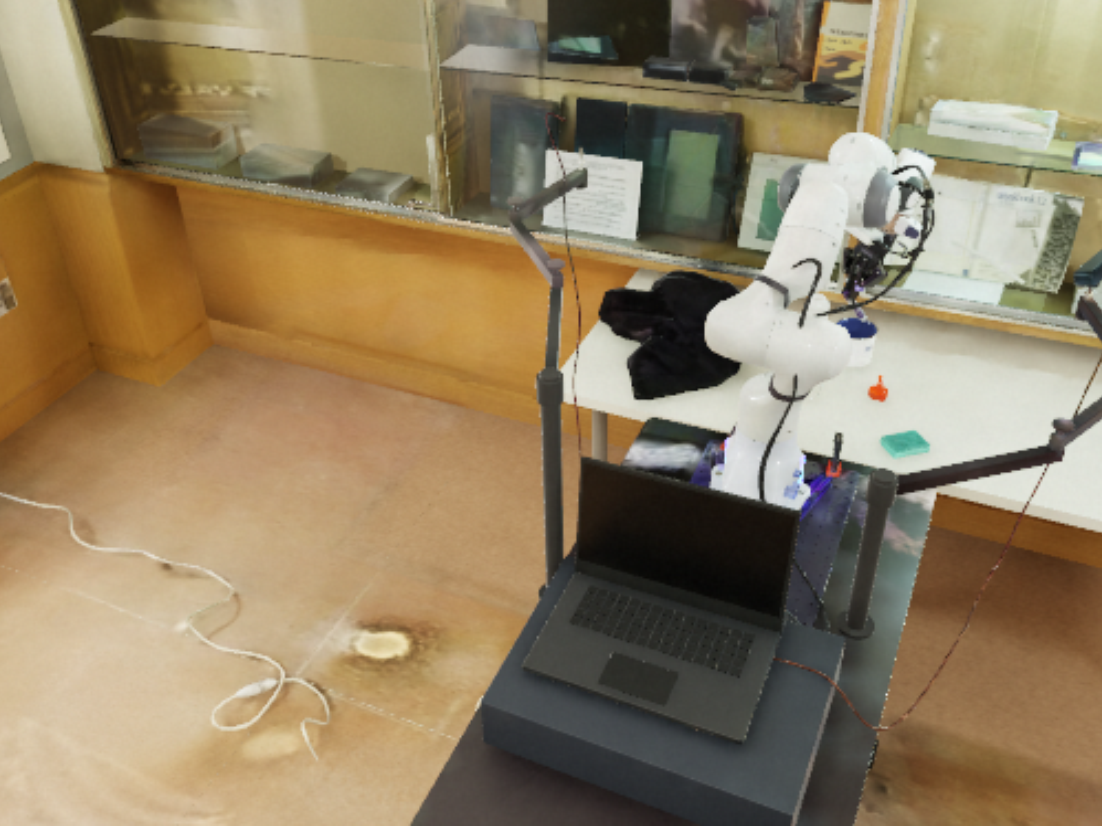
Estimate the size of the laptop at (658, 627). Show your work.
True span ≈ 35.6 cm
Endpoints: (635, 708), (699, 486)
Apparent span = √((699 − 635)² + (708 − 486)²) = 231 px
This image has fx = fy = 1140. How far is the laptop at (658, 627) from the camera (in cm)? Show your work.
Distance = focal length × true span ÷ apparent span = 1140 × 35.6 ÷ 231 = 175.7 cm
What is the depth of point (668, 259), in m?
2.998
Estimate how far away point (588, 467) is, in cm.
185.5
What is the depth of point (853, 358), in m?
2.691
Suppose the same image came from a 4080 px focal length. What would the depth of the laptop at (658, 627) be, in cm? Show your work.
Distance = focal length × true span ÷ apparent span = 4080 × 35.6 ÷ 231 = 628.8 cm
